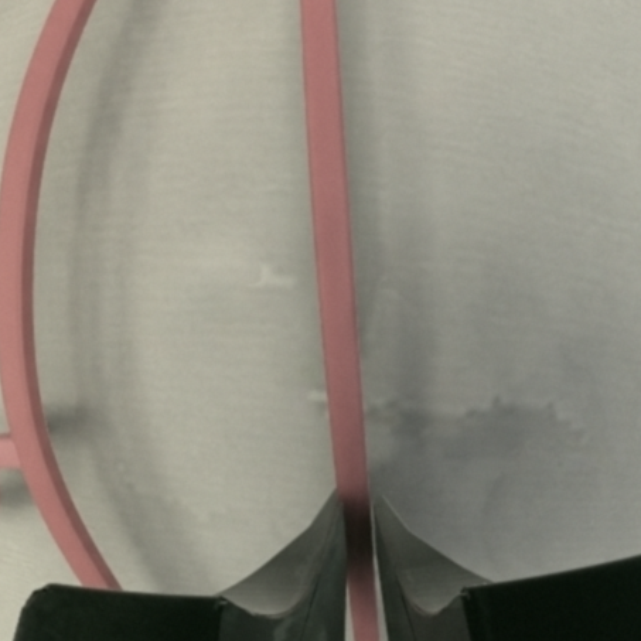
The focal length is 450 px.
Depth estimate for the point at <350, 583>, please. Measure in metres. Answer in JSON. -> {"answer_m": 0.12}
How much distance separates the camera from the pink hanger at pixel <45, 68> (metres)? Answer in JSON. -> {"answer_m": 0.11}
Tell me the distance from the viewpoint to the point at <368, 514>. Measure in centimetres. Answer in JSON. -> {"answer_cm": 12}
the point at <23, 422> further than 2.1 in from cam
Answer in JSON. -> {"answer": true}
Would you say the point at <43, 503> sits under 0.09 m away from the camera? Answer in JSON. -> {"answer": false}
